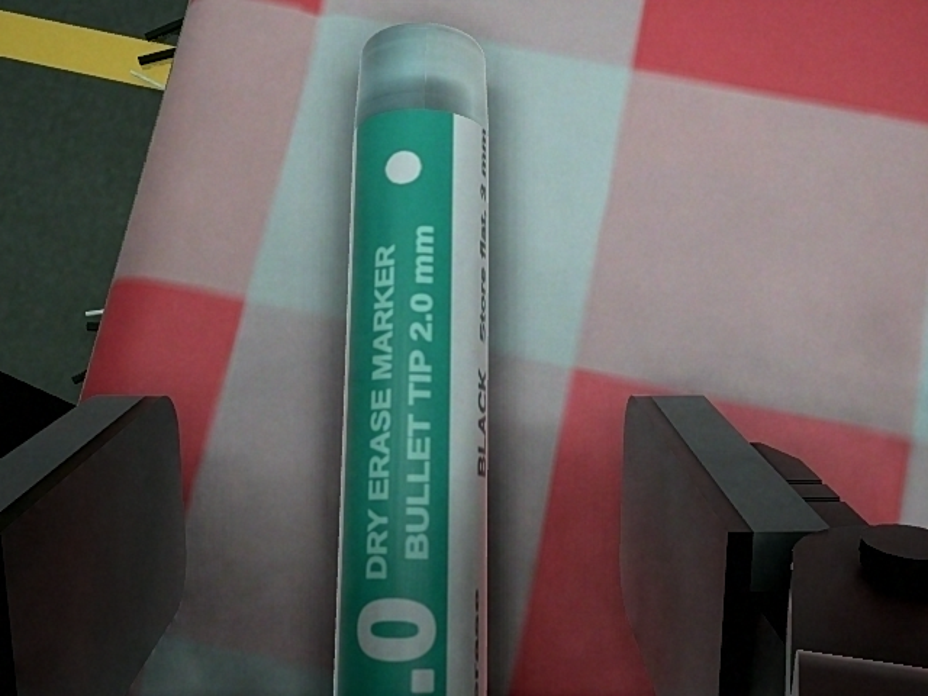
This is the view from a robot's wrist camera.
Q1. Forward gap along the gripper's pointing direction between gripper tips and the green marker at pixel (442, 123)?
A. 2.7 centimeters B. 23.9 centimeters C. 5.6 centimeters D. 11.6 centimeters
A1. A

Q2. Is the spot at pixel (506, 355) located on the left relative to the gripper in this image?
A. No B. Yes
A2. A

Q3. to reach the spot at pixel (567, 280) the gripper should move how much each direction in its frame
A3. 1.9 centimeters right, 1.7 centimeters up, 3.4 centimeters forward

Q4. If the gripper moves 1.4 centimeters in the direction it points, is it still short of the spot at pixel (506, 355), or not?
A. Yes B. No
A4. A

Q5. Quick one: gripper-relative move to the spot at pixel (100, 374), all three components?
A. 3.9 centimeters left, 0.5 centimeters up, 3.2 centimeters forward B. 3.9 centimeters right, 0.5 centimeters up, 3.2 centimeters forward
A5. A

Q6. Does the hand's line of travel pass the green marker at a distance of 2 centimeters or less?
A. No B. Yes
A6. A

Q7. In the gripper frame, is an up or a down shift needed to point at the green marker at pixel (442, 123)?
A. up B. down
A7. A

